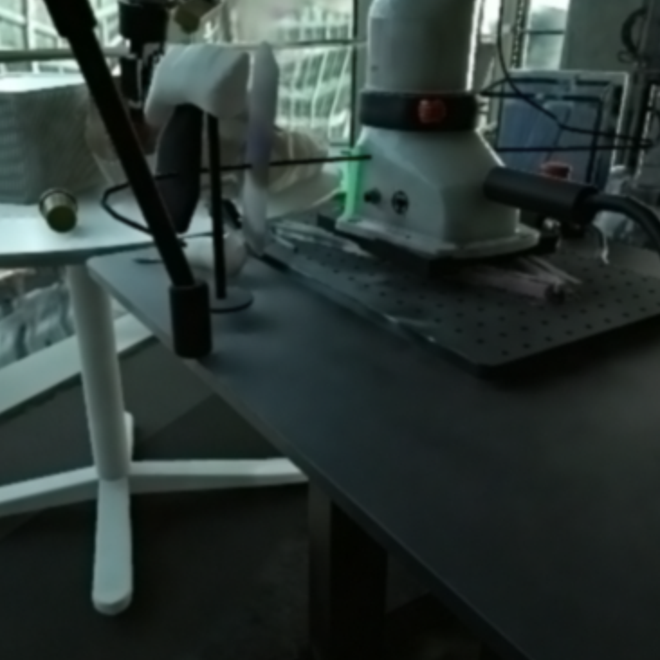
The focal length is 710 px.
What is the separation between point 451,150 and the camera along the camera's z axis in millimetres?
698

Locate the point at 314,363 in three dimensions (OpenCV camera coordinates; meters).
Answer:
(-0.013, 0.027, 0.566)

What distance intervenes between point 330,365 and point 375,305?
0.093m

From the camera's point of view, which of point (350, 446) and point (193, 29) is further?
point (193, 29)

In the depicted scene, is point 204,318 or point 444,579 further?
point 204,318

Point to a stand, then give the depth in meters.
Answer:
[222, 303], 0.636 meters

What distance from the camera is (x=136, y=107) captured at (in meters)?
1.080

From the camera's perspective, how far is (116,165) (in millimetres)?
1068

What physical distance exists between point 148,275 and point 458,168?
34.5 cm

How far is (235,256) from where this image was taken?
738 millimetres

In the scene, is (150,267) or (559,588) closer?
(559,588)

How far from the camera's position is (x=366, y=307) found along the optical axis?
24.87 inches

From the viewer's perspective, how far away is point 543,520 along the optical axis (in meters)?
0.387

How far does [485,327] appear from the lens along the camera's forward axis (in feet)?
1.942

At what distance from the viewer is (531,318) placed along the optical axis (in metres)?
0.613

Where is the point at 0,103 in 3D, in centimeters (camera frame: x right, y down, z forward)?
(-47.6, -32.7, 101.3)

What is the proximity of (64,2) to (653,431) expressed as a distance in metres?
0.461

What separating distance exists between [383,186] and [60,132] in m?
0.618
